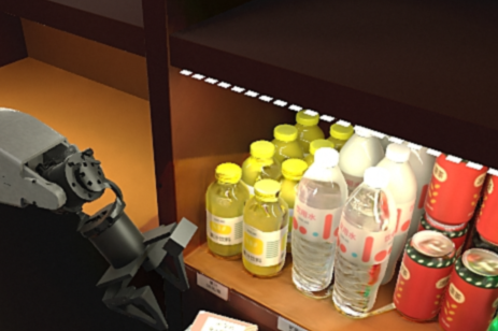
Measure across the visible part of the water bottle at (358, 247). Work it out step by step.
Physical size ≈ 7.0 cm
Edges: (336, 243), (390, 253)
Size in pixels = √((390 − 336)² + (253 − 243)²) = 55 px
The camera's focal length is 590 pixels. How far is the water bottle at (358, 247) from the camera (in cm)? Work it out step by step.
Depth = focal length × physical size ÷ size in pixels = 590 × 7.0 ÷ 55 = 75.1 cm
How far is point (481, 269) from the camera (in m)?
0.74
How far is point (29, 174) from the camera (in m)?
0.70
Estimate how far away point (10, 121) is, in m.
0.75
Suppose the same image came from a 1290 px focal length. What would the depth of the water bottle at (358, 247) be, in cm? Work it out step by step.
Depth = focal length × physical size ÷ size in pixels = 1290 × 7.0 ÷ 55 = 164.2 cm
